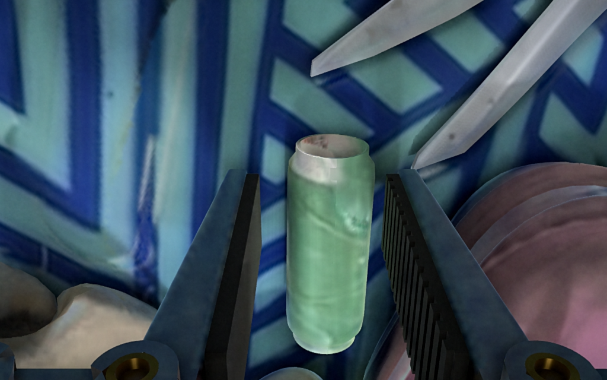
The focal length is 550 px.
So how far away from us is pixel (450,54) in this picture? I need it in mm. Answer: 139
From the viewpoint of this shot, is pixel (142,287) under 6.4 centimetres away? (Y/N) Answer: N
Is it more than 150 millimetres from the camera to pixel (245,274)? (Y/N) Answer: N
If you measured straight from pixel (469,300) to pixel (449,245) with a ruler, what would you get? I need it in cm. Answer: 1.6
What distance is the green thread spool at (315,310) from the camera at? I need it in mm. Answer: 141
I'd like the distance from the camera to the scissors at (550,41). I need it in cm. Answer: 13.5
